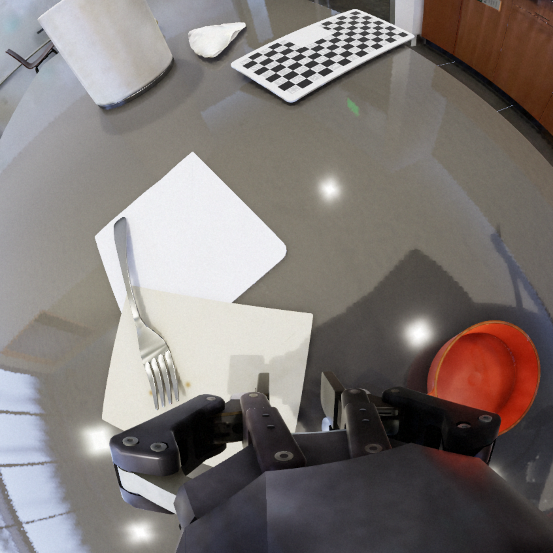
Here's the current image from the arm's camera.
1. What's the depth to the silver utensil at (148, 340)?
Approx. 21.6 centimeters
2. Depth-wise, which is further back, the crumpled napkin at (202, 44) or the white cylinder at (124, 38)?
The crumpled napkin
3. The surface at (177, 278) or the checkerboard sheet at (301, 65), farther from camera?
The checkerboard sheet at (301, 65)
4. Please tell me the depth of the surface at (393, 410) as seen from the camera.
Approx. 11.5 centimeters
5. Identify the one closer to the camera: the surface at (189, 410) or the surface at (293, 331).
The surface at (189, 410)
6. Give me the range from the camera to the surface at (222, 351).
Approx. 20.9 centimeters
